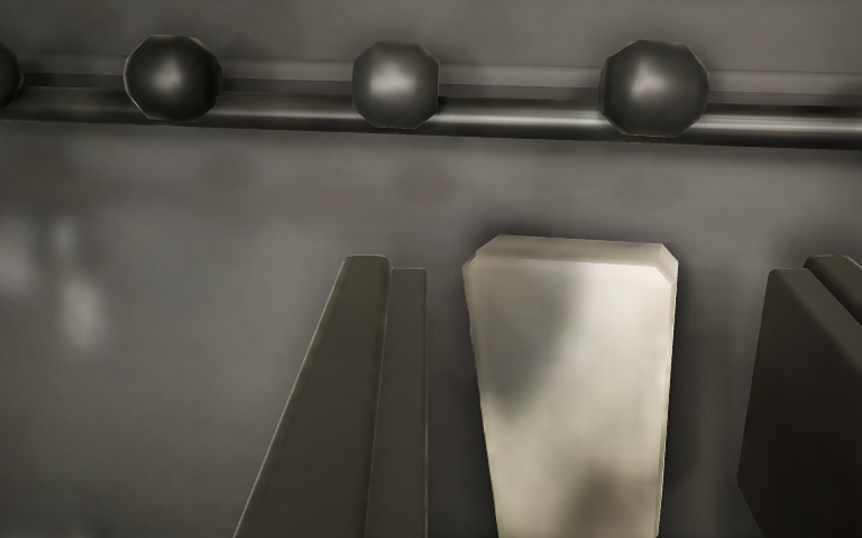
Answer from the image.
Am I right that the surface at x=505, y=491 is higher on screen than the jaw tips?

No

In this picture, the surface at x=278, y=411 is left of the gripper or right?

Left

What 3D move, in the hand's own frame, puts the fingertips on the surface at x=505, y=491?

Left: 0.6 centimeters, then down: 2.0 centimeters, then forward: 1.1 centimeters

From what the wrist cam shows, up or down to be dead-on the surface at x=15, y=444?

Down

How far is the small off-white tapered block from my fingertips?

~1.4 centimeters

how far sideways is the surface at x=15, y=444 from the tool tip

Left: 7.5 centimeters

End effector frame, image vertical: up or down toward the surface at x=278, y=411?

Down

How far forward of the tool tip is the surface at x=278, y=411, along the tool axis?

~3.2 centimeters

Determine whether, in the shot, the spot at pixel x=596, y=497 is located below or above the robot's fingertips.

Below

